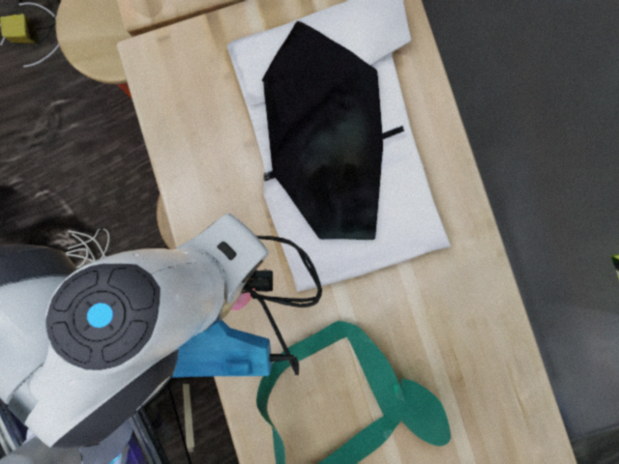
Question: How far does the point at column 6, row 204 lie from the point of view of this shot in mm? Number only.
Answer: 1828

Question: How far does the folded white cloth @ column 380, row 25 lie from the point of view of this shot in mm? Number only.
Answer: 691

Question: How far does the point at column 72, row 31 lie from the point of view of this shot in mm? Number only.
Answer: 1075

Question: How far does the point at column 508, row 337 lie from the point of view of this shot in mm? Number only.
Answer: 670

